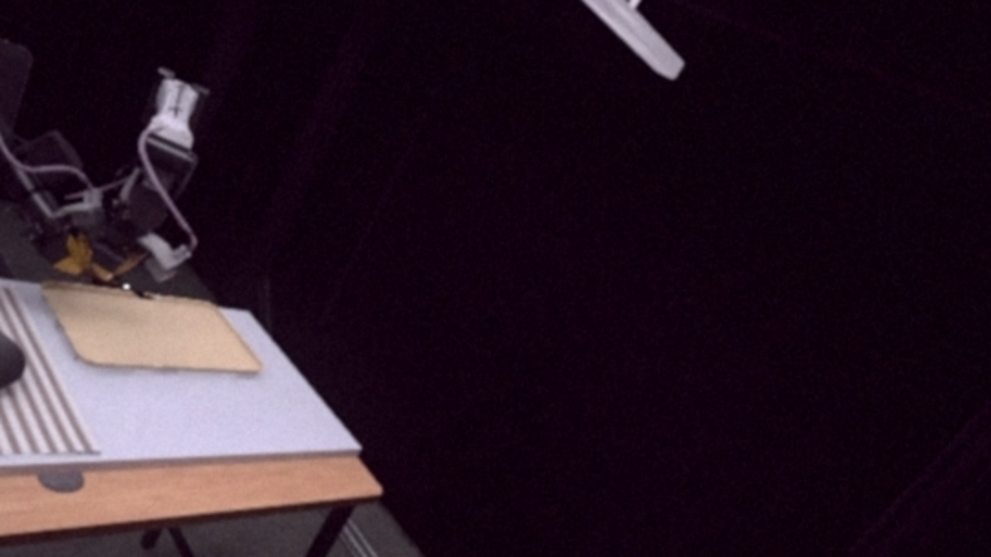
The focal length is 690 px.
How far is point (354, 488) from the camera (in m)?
1.29
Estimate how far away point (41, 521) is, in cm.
87.6
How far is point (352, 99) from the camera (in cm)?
270.9
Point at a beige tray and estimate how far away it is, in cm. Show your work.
Location: (116, 332)
Opposite edges: (56, 321), (252, 348)
Apparent size = √((252 − 56)² + (348 − 321)²) = 198 px
Physical size ≈ 38.5 cm
Depth = focal length × physical size ÷ apparent size = 690 × 38.5 ÷ 198 = 134.2 cm
